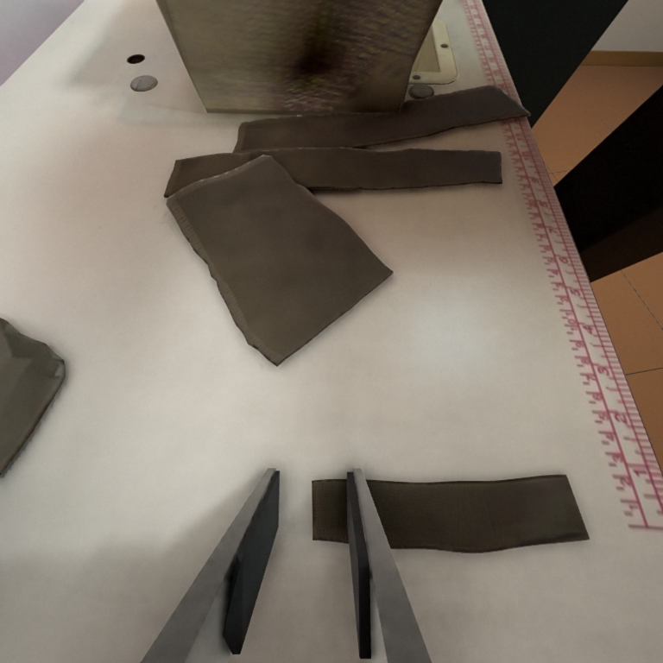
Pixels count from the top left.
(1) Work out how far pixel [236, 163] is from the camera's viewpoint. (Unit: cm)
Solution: That's 15.8 centimeters.
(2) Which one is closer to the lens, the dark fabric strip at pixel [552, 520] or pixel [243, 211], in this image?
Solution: The dark fabric strip at pixel [552, 520] is closer to the camera.
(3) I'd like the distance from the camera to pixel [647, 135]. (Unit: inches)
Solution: Roughly 9.4 inches from the viewpoint.
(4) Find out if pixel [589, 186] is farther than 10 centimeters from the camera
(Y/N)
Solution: Y.
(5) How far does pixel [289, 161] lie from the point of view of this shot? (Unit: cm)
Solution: The camera is 15.8 centimeters from pixel [289, 161].
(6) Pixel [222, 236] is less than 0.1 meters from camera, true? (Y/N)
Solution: N.
